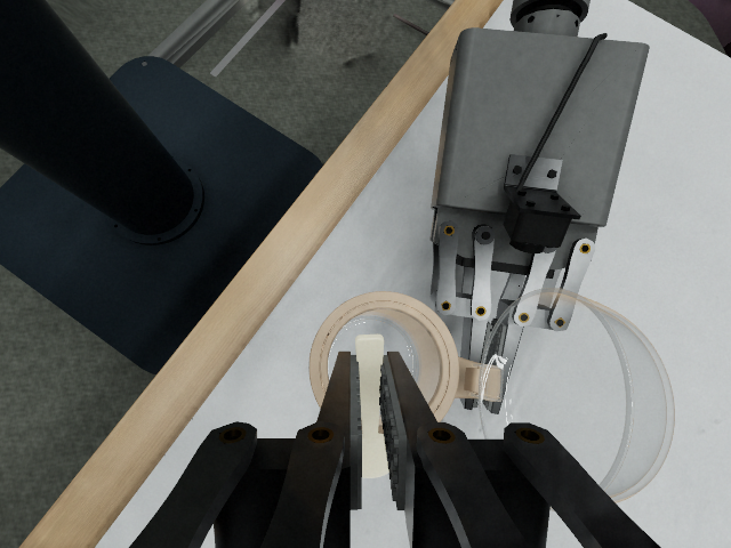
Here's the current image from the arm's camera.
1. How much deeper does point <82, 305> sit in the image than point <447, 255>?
45.9 centimeters
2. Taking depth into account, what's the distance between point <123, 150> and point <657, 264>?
62.0 centimeters
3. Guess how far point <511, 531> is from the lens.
6.2 centimeters
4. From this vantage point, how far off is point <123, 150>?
49.8 centimeters
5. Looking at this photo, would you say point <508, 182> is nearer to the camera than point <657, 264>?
yes
